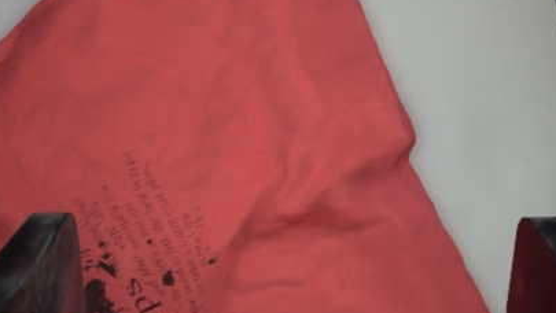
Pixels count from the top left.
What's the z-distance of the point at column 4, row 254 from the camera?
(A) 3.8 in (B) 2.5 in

(A) 3.8 in

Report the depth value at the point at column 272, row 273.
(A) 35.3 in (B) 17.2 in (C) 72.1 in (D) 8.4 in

(B) 17.2 in

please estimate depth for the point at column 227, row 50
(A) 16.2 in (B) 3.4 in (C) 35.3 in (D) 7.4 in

(A) 16.2 in

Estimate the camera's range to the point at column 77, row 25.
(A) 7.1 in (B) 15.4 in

(B) 15.4 in

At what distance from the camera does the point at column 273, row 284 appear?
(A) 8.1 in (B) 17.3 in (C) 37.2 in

(B) 17.3 in

